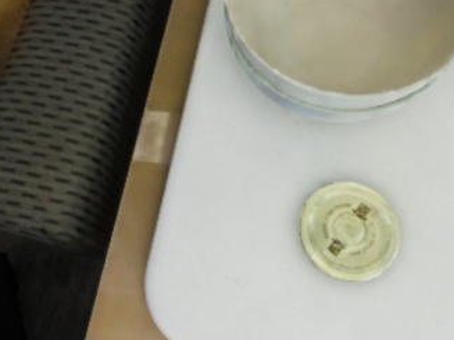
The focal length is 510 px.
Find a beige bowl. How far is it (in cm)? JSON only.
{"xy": [365, 24], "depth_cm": 36.8}
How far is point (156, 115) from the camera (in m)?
0.428
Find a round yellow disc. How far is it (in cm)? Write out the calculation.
Position in the image: (339, 242)
Edges: (313, 267), (384, 197)
Size in pixels = √((384 − 313)² + (267 − 197)²) = 100 px
True size ≈ 6.7 cm
Depth = focal length × true size ÷ size in pixels = 510 × 6.7 ÷ 100 = 34.2 cm
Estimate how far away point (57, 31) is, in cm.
48.1
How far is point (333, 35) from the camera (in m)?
0.368
